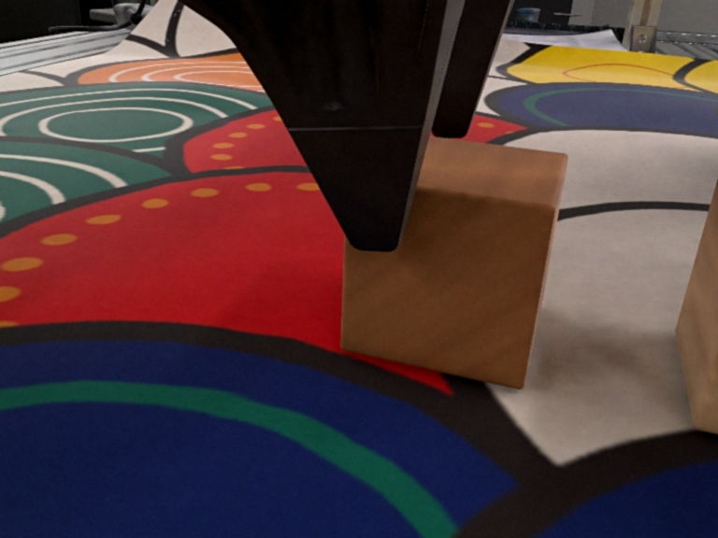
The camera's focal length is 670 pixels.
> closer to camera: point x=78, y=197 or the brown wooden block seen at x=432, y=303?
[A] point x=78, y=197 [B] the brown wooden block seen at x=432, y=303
[B]
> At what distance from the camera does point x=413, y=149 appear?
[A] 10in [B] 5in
[B]
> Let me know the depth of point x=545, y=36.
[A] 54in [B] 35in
[B]
